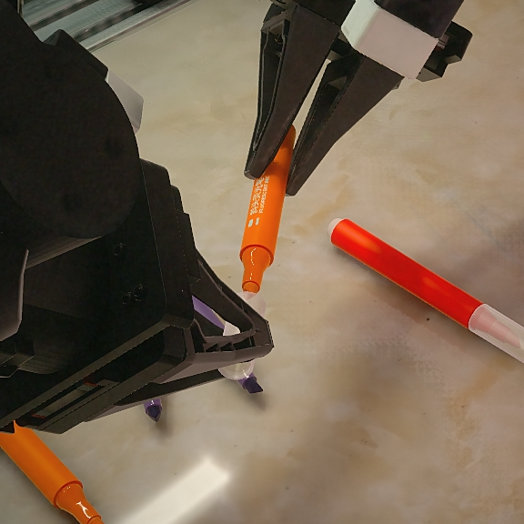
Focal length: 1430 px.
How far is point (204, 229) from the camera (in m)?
0.76
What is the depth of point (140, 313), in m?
0.48
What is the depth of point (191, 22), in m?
0.92
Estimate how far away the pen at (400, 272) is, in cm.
76.6
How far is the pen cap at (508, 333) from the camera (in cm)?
69.2
